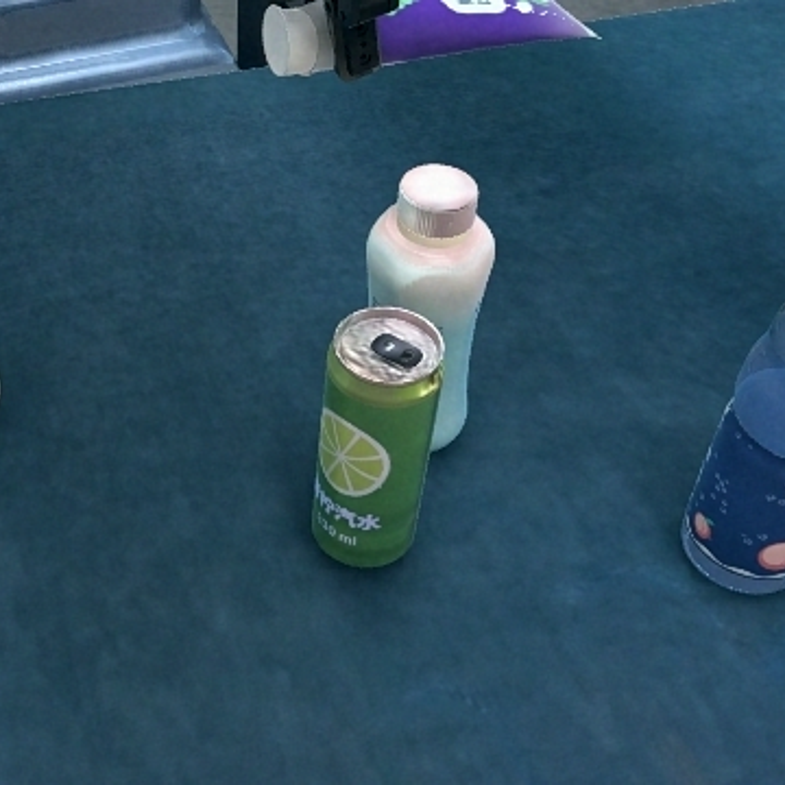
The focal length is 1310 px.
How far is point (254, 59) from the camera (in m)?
1.252
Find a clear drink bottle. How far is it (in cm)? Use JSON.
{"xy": [746, 487], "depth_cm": 64.5}
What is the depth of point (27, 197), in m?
0.924
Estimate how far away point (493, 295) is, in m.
0.863
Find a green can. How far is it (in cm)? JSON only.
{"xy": [389, 408], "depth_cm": 60.9}
